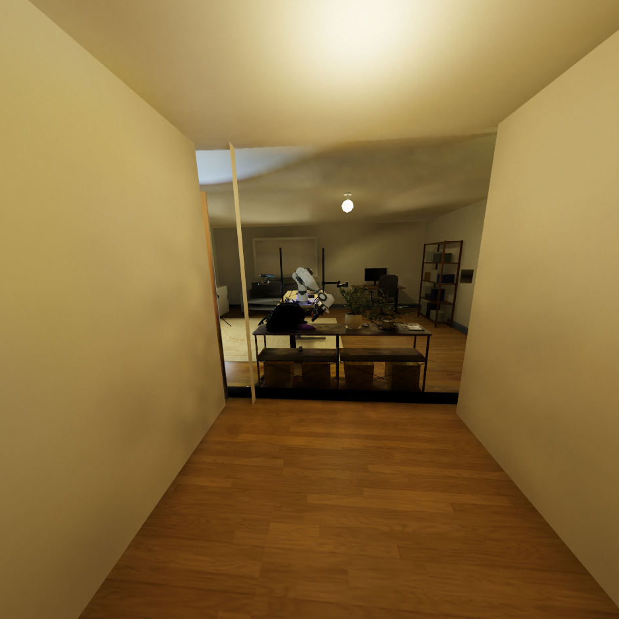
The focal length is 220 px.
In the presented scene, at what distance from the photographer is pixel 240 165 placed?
7.152 ft

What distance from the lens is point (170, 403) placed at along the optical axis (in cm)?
149.6

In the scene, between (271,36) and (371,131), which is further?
(371,131)

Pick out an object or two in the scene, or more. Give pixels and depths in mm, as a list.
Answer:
- green potted plant [355,316]: 2210 mm
- black bag [292,313]: 2178 mm

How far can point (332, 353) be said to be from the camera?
95.56 inches

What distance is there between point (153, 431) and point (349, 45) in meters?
2.30

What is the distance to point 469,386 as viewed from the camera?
1.92 metres

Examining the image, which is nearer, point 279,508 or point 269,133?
point 279,508

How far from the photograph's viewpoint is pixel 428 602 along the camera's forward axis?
3.211 feet

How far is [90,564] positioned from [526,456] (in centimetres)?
241.6

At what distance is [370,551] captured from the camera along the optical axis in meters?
1.15

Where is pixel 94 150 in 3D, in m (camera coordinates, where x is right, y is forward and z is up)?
(-1.004, 1.002, 0.740)

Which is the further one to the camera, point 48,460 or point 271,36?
point 271,36

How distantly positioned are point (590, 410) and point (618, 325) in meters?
0.43

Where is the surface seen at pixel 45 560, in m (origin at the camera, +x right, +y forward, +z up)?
(-1.014, 0.841, -0.968)

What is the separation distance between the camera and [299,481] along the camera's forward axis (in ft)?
4.96

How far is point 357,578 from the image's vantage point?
3.461 feet

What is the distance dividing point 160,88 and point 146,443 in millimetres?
2037
